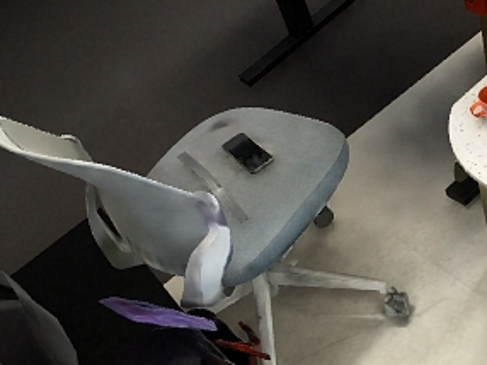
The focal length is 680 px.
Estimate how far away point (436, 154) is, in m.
1.985
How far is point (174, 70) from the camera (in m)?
2.771
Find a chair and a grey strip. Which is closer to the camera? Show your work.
Chair: pixel (181, 237), depth: about 133.9 cm
Grey strip: pixel (239, 212), depth: about 147.4 cm
Compare the depths: 133.9 < 147.4
Answer: chair
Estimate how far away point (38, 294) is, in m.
2.226
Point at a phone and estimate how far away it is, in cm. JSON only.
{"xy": [263, 159], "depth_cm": 153.9}
